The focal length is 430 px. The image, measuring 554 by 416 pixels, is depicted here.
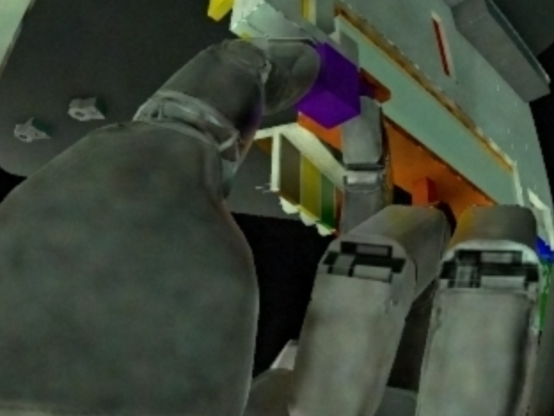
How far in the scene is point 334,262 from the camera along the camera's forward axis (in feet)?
0.236

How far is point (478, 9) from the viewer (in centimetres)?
25.2

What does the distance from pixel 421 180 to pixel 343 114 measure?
0.094 meters

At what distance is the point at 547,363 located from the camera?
0.067 meters

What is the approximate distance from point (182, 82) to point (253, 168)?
50.4cm

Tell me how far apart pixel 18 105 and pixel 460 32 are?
1.571 feet

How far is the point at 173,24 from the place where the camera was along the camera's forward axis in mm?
316

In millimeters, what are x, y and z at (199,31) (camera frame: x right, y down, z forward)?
(-64, -141, 324)

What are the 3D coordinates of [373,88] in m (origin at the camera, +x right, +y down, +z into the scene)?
(0.035, -0.042, 0.148)

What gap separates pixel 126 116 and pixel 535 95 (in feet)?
1.400

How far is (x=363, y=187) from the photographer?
0.137 m

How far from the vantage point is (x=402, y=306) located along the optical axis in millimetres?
66

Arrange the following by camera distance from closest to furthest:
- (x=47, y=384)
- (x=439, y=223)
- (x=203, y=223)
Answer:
(x=47, y=384)
(x=203, y=223)
(x=439, y=223)

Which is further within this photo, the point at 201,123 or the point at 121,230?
the point at 201,123

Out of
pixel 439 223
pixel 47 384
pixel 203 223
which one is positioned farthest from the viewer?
pixel 439 223

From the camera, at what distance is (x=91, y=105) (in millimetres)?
421

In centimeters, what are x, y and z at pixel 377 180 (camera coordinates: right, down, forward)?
(3.2, -0.8, 13.7)

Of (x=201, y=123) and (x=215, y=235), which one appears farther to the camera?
(x=201, y=123)

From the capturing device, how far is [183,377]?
0.043 meters

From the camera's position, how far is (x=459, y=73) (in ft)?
0.794

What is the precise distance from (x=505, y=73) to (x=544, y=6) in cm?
6.6

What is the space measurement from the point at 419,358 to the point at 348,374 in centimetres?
3.8

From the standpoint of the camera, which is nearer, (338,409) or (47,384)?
(47,384)
